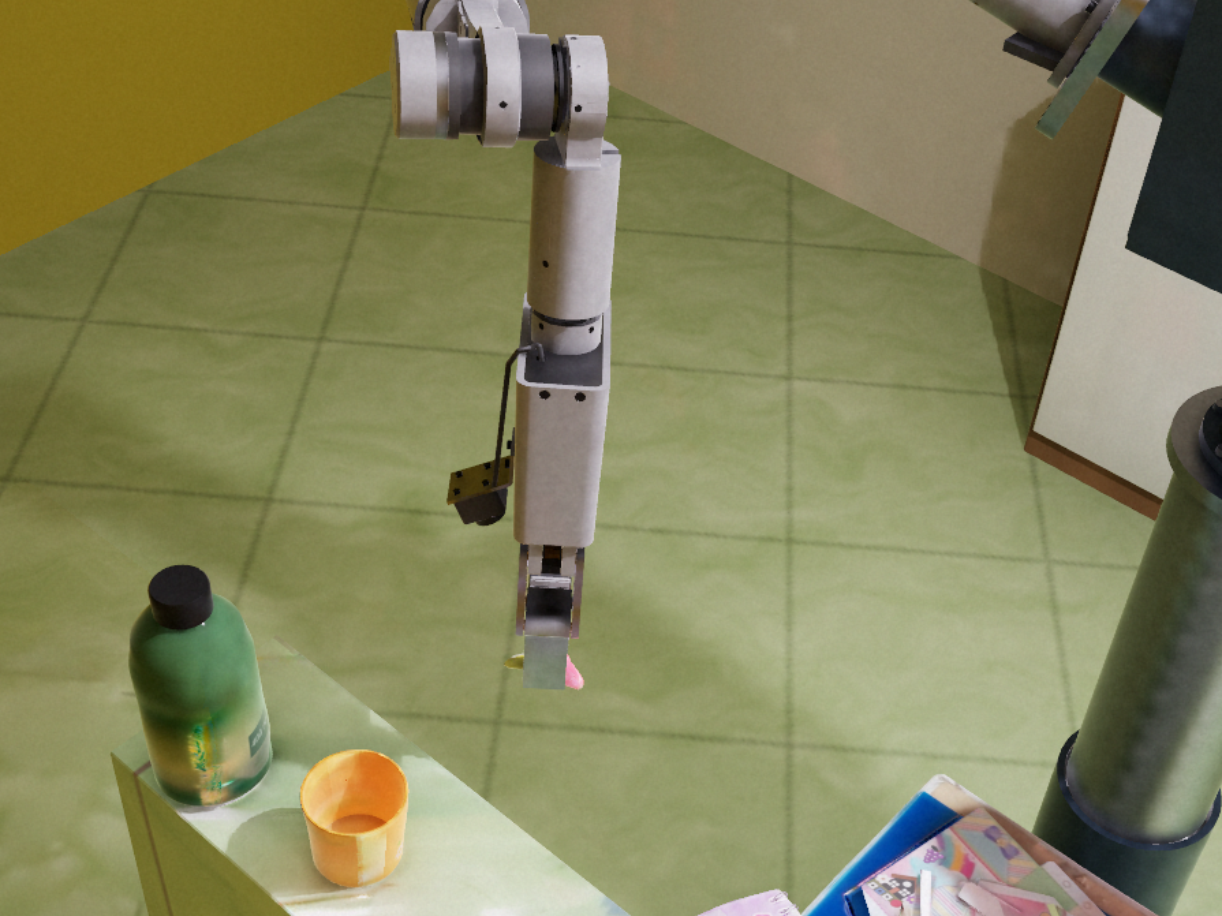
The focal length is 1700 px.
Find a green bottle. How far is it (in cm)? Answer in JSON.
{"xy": [180, 720], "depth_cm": 90.2}
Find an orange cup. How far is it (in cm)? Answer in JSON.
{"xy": [347, 791], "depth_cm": 94.3}
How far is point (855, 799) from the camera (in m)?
2.567
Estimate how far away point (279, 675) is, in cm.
103.0
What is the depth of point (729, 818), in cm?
252.6
